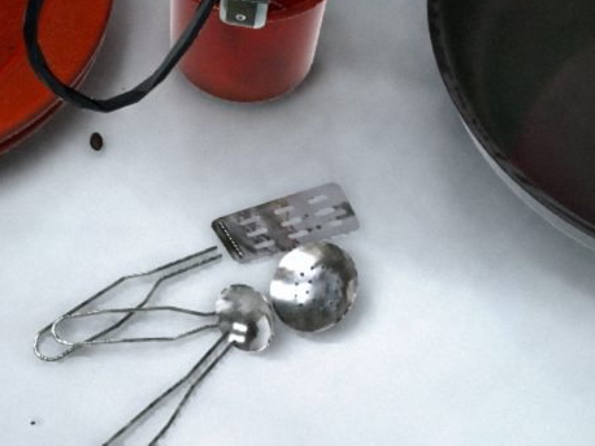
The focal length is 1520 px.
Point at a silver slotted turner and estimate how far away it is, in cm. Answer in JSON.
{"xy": [227, 232], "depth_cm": 76.9}
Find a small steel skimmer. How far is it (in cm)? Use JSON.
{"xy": [287, 290], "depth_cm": 75.6}
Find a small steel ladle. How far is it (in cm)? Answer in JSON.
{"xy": [238, 321], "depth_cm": 74.1}
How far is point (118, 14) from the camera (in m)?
0.842
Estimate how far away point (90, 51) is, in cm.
78.2
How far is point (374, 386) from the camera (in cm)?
73.8
